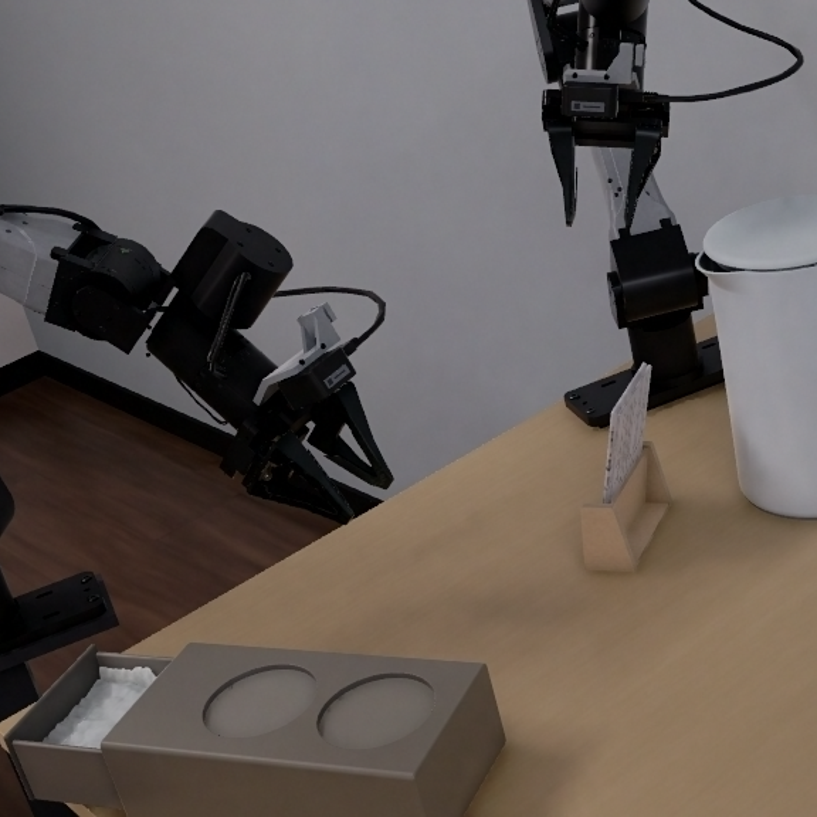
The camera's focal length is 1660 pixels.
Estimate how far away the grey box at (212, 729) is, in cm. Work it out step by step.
Real span ≈ 35.8 cm
Endpoints: (9, 729), (503, 729)
Apparent span = 503 - 9 = 494 px
Distance = focal length * real span / apparent span = 1660 * 35.8 / 494 = 120.3 cm
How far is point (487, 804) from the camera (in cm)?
109.8
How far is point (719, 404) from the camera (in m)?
1.538
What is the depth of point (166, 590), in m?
2.943
